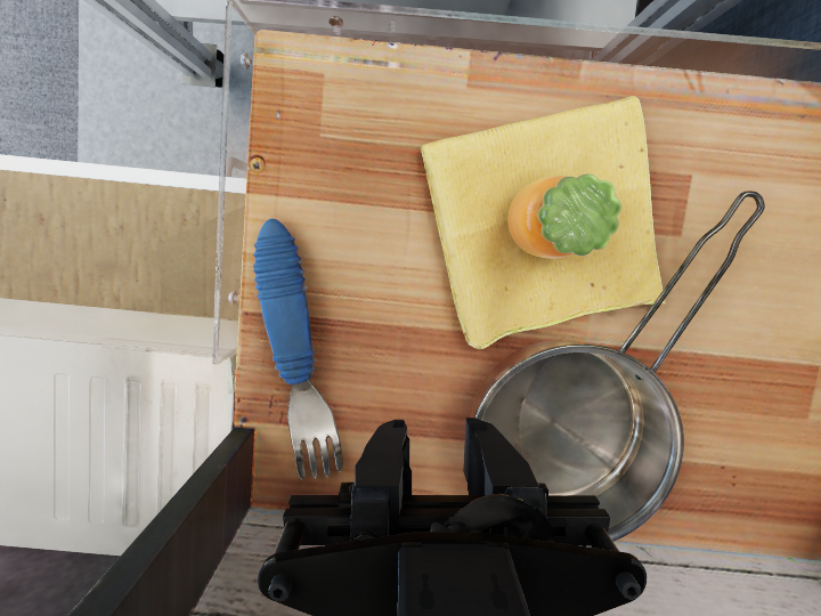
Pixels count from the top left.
the silver metal pan seen at (630, 435) left-right offset from the jaws = right by 4.3 inches
the fork left-right offset from the jaws = left by 2.7 inches
the point at (14, 440) left-right offset from the jaws = left by 8.9 inches
the point at (67, 467) left-right offset from the jaws = left by 7.8 inches
the point at (316, 107) left-right offset from the jaws = left by 2.2 inches
forward gap from the fingertips along the gripper's pointing direction to the fork = 1.3 inches
